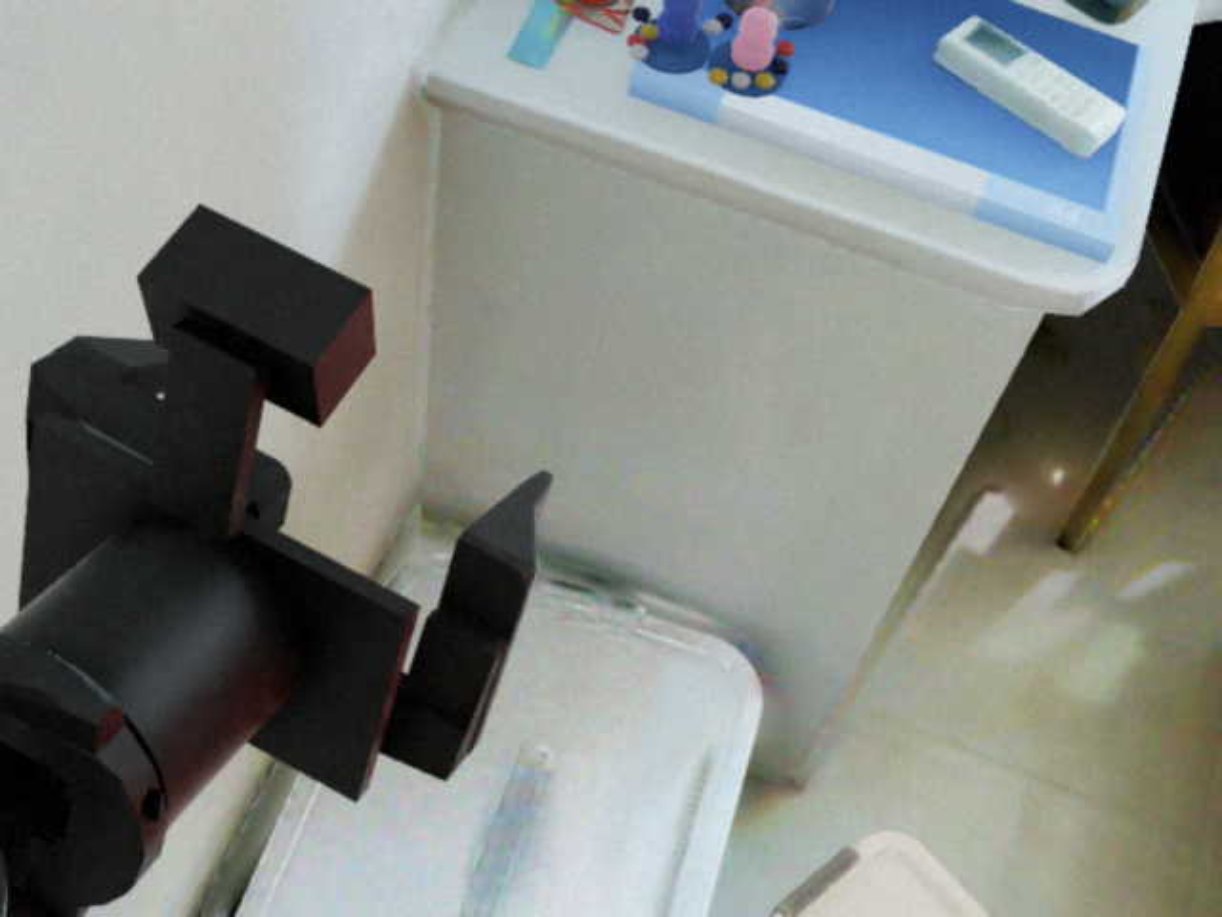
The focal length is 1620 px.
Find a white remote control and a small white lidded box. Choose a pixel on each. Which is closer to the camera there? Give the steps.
White remote control: pixel (976, 46), depth: about 102.9 cm
Small white lidded box: pixel (841, 864), depth: about 139.3 cm
Depths: 102.9 < 139.3
Closer to the camera: white remote control
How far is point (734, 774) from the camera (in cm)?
132.2
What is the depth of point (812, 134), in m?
0.99
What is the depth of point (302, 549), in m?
0.37
